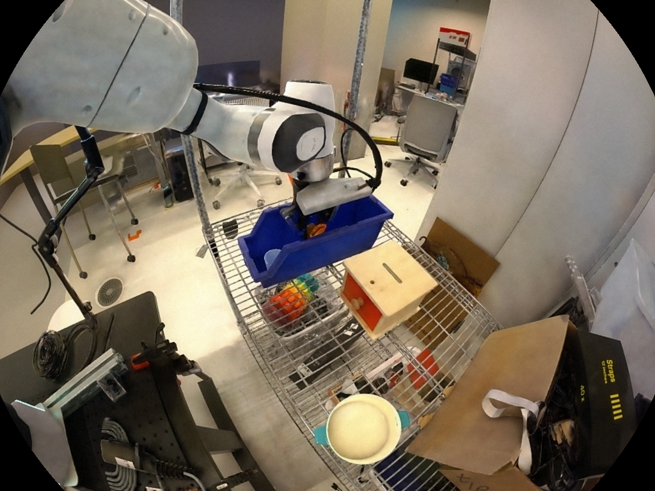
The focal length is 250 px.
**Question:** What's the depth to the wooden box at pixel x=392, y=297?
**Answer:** 45.0 cm

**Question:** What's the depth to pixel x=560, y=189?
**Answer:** 68.5 cm

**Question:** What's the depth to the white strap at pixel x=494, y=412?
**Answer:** 26.5 cm

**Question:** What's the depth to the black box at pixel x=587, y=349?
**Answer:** 22.6 cm

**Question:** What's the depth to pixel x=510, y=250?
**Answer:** 98.4 cm

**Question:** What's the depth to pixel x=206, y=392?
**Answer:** 86.8 cm

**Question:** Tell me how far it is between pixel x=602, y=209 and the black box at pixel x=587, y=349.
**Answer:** 77.8 cm

